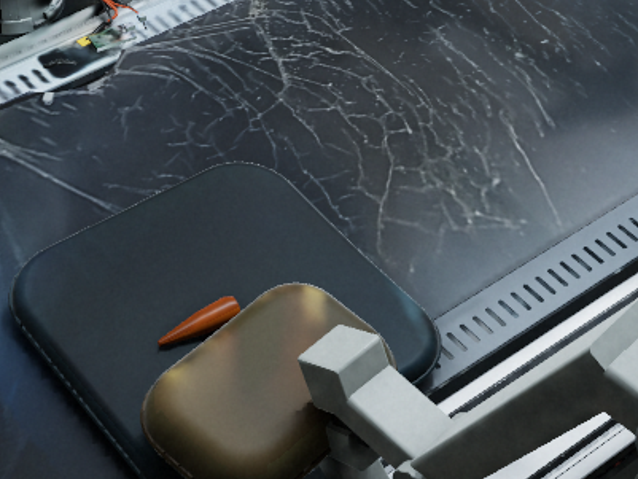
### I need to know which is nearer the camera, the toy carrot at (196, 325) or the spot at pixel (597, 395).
the spot at pixel (597, 395)

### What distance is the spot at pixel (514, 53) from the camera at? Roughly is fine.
41 inches

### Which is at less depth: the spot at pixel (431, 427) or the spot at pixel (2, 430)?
the spot at pixel (431, 427)

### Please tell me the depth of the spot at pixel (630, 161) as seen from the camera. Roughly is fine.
38 inches

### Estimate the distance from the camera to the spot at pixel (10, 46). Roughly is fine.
39 inches

